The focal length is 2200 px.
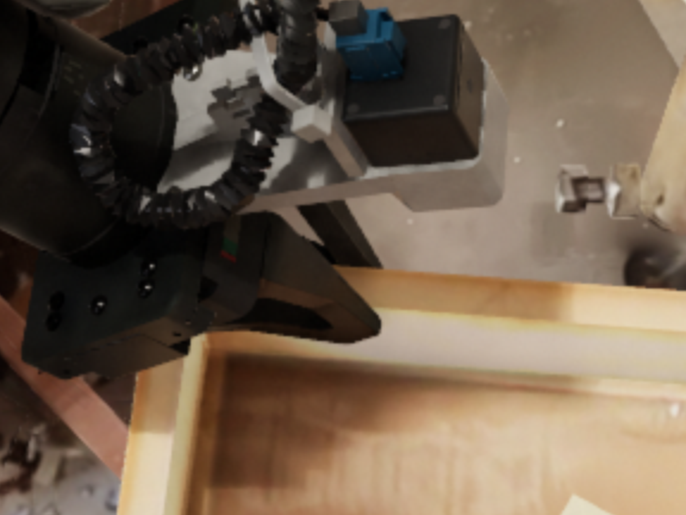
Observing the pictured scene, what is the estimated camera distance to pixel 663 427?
674mm

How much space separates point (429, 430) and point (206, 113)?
0.149 meters

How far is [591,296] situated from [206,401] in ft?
0.406

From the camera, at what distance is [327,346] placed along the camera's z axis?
2.227 feet

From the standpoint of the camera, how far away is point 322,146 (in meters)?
0.563

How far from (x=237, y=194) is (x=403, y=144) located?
0.043 metres

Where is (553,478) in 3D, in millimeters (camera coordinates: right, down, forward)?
(64, 66, 667)

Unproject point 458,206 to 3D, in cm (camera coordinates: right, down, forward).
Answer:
(3.0, -1.3, 56.5)

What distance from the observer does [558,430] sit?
2.212ft

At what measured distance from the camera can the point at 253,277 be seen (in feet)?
1.909

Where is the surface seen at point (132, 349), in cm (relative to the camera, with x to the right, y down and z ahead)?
(-5.6, 2.4, 58.2)

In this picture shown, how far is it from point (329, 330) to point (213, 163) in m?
0.098

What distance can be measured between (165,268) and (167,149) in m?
0.032

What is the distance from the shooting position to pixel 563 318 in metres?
0.648

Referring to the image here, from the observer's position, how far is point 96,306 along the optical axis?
0.583 meters

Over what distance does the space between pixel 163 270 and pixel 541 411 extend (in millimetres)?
157

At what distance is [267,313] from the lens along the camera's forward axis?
25.42 inches

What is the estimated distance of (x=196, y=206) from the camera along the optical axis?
21.62 inches
